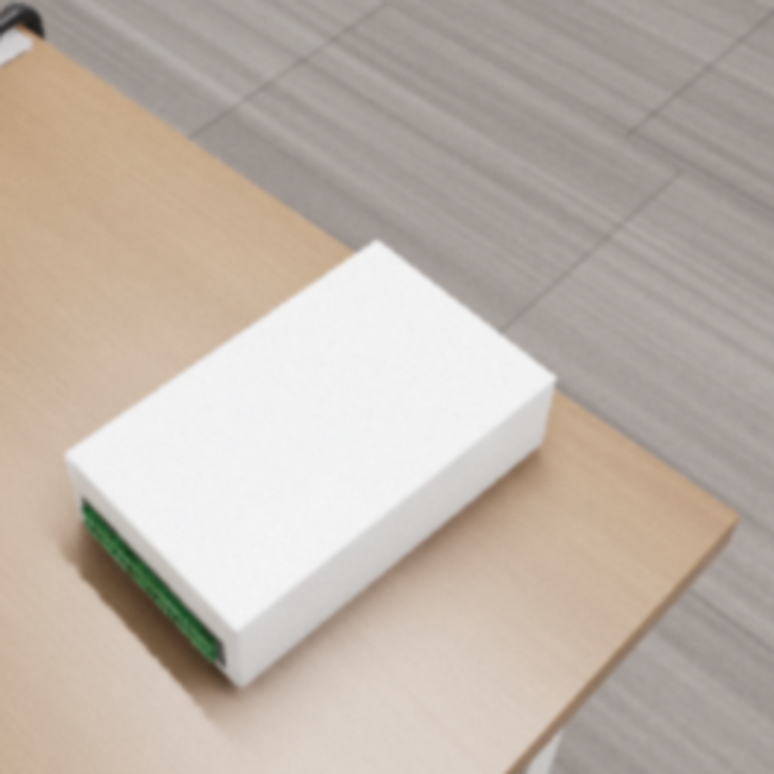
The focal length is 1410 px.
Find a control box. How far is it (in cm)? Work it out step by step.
Location: (180, 494)
Opposite edges: (138, 584), (471, 312)
Apparent size = √((471 − 138)² + (584 − 312)²) = 430 px
Actual size ≈ 27.2 cm
Distance = focal length × actual size / apparent size = 1410 × 27.2 / 430 = 89.2 cm
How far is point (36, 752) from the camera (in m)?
0.81
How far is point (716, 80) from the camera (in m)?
2.27
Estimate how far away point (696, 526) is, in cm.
88.9
